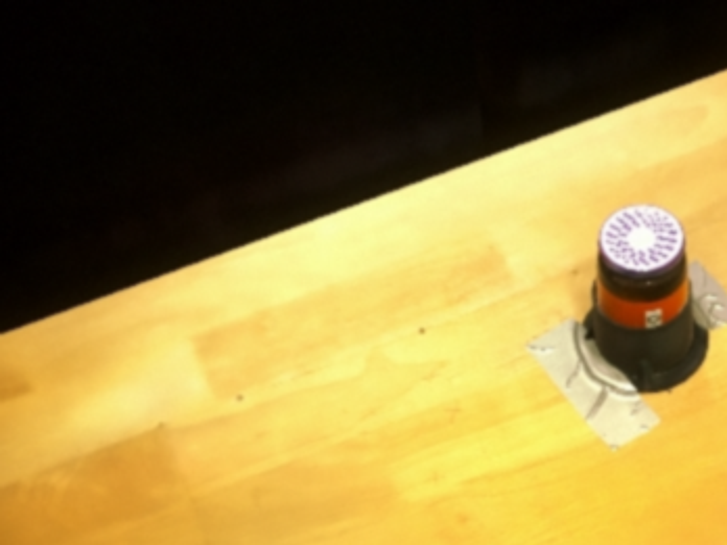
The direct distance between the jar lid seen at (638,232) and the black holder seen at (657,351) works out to 0.11 metres.
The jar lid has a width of 0.07 metres.
